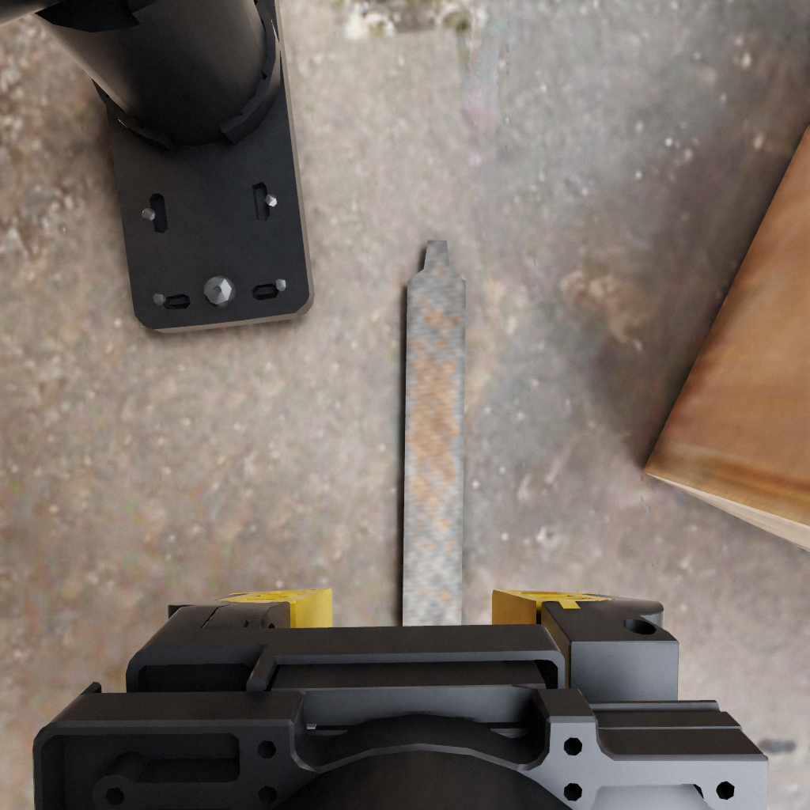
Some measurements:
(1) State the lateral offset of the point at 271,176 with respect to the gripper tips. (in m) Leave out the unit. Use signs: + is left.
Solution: 0.054
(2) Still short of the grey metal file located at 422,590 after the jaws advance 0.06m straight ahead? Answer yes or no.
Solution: no
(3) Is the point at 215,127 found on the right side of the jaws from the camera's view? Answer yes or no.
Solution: no
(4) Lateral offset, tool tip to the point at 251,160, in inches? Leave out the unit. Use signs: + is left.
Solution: 2.4
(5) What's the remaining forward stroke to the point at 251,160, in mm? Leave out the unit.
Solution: 28
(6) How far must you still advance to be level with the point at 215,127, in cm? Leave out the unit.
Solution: 2.0
